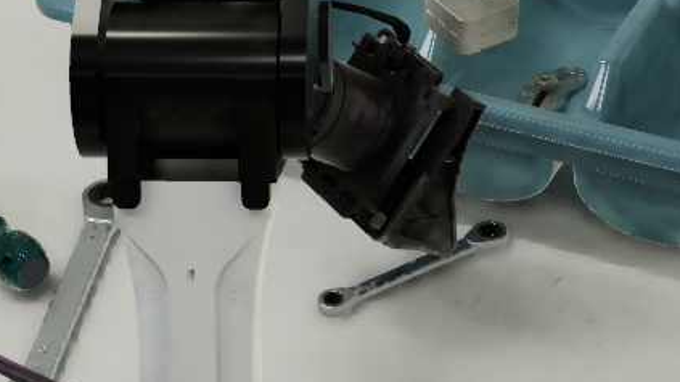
Measure how far the small silver wrench at column 338, row 307 and the large silver ratchet wrench at column 68, row 284 are from each other.
Answer:
0.17 metres
Measure how far pixel column 280, row 289 and pixel column 537, row 8 are from each other.
Answer:
0.35 metres
Measure how far pixel column 584, row 368 and pixel column 36, row 39 are from each other.
Answer:
0.53 metres
Measure how far pixel column 386, row 342 and pixel column 579, row 127 are from each other.
Answer:
0.18 metres
